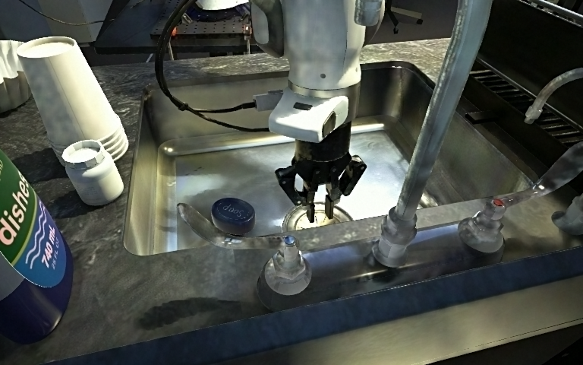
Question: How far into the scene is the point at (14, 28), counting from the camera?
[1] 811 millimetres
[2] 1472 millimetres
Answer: [2]

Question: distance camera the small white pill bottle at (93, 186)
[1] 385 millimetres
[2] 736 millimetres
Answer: [1]

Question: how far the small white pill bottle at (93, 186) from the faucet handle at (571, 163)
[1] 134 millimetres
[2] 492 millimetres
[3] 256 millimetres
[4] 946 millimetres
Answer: [2]

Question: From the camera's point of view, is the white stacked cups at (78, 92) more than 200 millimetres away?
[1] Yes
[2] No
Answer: [1]

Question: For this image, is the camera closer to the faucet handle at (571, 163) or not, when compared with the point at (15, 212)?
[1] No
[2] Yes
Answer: [1]

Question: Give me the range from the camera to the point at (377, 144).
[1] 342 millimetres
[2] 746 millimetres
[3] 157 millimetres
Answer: [2]

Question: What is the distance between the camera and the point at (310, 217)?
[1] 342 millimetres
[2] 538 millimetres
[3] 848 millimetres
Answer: [2]

